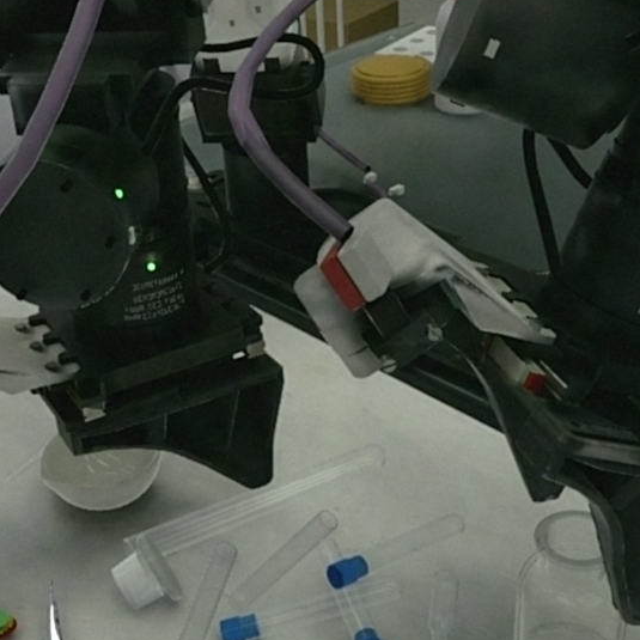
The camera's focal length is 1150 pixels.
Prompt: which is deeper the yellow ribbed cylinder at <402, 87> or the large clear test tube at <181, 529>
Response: yellow ribbed cylinder

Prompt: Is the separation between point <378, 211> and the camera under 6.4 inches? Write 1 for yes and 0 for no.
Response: 0

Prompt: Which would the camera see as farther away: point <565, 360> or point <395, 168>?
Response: point <395, 168>

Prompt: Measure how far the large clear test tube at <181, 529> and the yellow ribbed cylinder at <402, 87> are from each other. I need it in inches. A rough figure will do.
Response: 25

